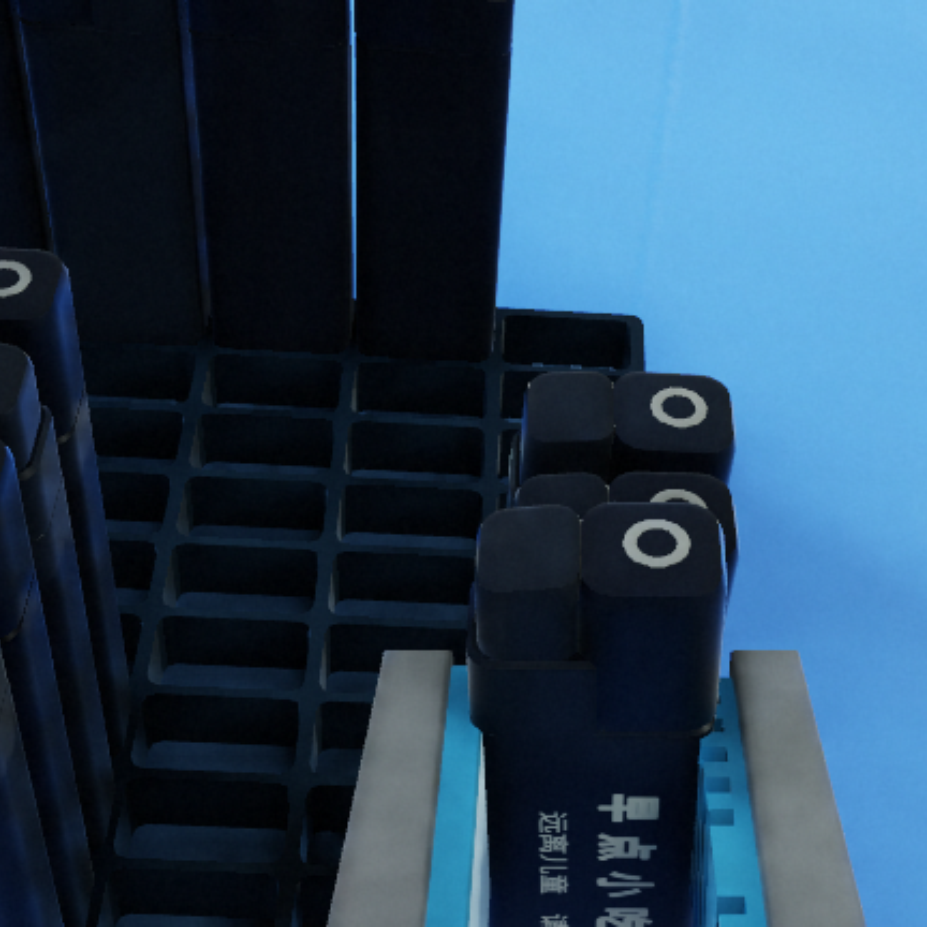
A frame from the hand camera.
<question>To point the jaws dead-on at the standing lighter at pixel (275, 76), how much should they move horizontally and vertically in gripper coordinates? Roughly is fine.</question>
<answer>left 4 centimetres, up 3 centimetres</answer>
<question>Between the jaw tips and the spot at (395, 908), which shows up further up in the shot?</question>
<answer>the jaw tips</answer>
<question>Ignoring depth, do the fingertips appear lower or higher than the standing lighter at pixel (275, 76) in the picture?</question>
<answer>lower</answer>
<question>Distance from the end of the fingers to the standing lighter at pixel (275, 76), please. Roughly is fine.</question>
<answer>approximately 11 centimetres</answer>
